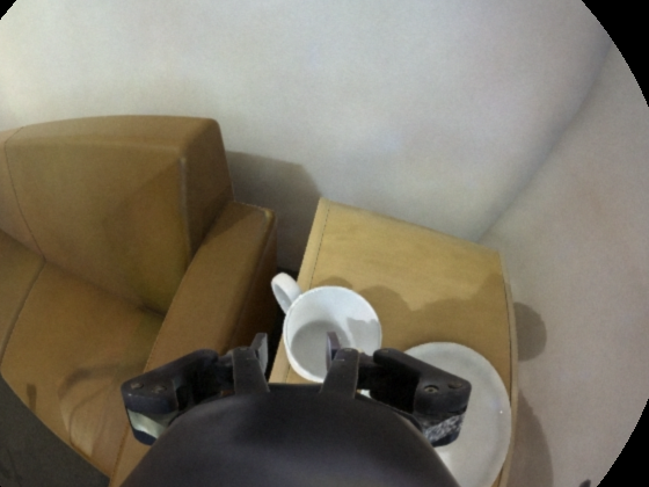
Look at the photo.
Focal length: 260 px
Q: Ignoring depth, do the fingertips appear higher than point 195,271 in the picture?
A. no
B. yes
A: A
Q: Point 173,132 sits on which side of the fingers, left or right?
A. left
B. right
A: A
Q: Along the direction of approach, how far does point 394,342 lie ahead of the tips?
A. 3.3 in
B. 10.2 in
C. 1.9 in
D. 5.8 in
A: D
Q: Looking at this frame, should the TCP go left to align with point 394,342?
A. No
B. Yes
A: A
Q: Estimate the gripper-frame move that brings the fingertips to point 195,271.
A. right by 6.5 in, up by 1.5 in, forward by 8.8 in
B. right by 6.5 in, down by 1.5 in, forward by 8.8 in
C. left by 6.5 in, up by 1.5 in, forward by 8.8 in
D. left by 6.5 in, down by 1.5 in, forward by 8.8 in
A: C
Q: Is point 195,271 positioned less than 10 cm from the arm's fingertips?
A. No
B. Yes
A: A
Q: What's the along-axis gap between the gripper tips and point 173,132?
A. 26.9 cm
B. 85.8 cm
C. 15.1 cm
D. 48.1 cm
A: C
